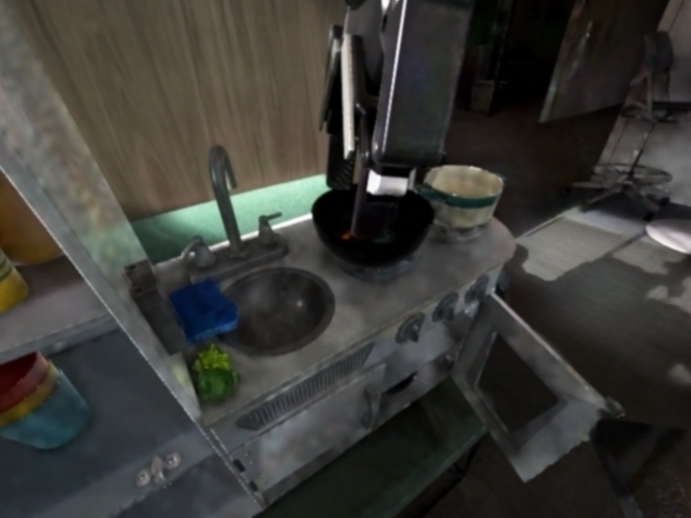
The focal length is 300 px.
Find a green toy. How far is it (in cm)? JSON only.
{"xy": [220, 380], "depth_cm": 29.9}
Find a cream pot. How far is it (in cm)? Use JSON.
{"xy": [478, 188], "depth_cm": 55.0}
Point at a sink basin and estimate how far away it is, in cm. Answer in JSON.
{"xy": [267, 331], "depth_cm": 46.6}
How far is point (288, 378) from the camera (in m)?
0.34
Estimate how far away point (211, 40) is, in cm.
70.6
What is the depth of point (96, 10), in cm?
58.8
